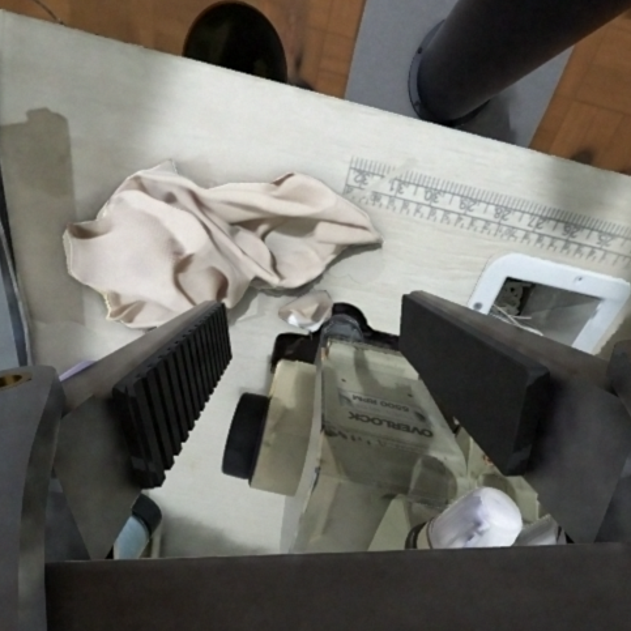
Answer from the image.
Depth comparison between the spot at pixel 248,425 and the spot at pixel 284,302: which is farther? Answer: spot at pixel 284,302
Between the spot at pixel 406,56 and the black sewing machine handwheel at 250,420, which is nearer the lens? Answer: black sewing machine handwheel at 250,420
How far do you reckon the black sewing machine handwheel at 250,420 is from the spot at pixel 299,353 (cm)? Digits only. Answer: 11
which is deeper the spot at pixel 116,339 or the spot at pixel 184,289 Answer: spot at pixel 116,339
